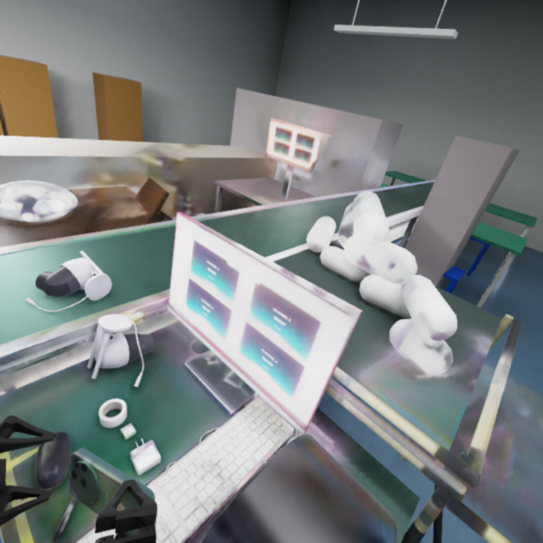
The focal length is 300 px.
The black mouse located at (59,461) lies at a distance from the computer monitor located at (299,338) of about 510 mm.
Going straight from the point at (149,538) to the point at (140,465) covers 284 mm.
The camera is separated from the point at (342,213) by 1976 mm.
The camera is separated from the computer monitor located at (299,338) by 603 mm.
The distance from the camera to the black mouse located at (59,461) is 567 mm.
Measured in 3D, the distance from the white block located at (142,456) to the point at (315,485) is 368 mm.
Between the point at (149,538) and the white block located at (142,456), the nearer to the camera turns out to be the point at (149,538).
